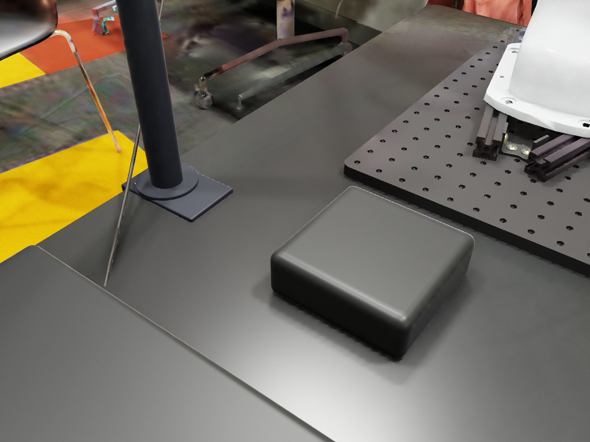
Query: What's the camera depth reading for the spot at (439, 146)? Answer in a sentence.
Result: The estimated depth of the spot at (439, 146) from the camera is 63.8 centimetres.
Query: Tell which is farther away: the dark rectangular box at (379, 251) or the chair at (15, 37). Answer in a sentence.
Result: Between the dark rectangular box at (379, 251) and the chair at (15, 37), the one lying at greater depth is the chair.
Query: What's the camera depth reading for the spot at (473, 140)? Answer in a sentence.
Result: The spot at (473, 140) lies at roughly 64.7 centimetres from the camera.
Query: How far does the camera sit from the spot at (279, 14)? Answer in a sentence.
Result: The spot at (279, 14) has a depth from the camera of 244.0 centimetres.
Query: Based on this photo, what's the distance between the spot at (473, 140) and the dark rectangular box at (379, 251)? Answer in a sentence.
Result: distance from the spot at (473, 140) to the dark rectangular box at (379, 251) is roughly 24.8 centimetres
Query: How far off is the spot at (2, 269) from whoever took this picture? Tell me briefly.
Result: The spot at (2, 269) is at a depth of 38.1 centimetres.
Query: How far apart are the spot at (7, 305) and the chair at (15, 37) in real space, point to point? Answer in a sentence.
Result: The straight-line distance between the spot at (7, 305) and the chair at (15, 37) is 162.3 centimetres.
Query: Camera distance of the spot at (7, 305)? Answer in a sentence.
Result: The distance between the camera and the spot at (7, 305) comes out to 35.7 centimetres.
